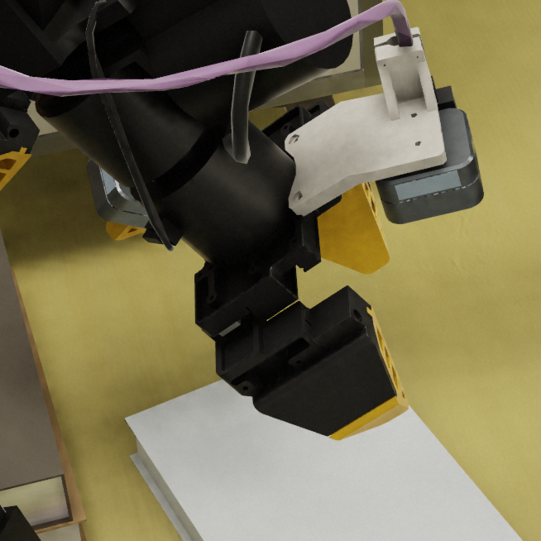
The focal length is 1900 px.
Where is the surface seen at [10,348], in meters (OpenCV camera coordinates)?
(-0.171, 0.051, 1.252)

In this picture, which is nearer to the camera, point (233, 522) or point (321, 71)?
point (321, 71)

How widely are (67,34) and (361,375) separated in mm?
184

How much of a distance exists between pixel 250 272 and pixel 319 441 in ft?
1.498

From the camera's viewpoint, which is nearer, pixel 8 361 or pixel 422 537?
pixel 422 537

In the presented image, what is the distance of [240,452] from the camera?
1.228 m

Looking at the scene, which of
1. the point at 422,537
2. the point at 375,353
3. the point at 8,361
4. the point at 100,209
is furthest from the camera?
the point at 8,361

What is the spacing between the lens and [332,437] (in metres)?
0.805

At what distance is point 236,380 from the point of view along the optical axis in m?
0.792

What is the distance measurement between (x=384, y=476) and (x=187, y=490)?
125mm

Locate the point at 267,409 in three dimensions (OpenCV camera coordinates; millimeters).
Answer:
(-1, 58, 793)

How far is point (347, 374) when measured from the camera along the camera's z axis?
782mm

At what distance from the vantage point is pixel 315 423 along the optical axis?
2.623 feet

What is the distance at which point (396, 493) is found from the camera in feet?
3.905

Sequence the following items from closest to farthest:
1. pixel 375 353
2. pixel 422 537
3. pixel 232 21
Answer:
pixel 232 21 < pixel 375 353 < pixel 422 537

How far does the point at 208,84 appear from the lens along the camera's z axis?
72.5cm

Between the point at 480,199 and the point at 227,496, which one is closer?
the point at 480,199

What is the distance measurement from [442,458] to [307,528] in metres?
0.102

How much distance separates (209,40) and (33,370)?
0.556m

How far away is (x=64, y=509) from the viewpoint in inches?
46.61

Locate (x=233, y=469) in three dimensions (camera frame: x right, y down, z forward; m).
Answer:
(-0.024, 0.127, 1.216)

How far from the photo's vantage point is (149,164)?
76.6 centimetres

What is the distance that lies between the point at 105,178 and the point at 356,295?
29.1 cm
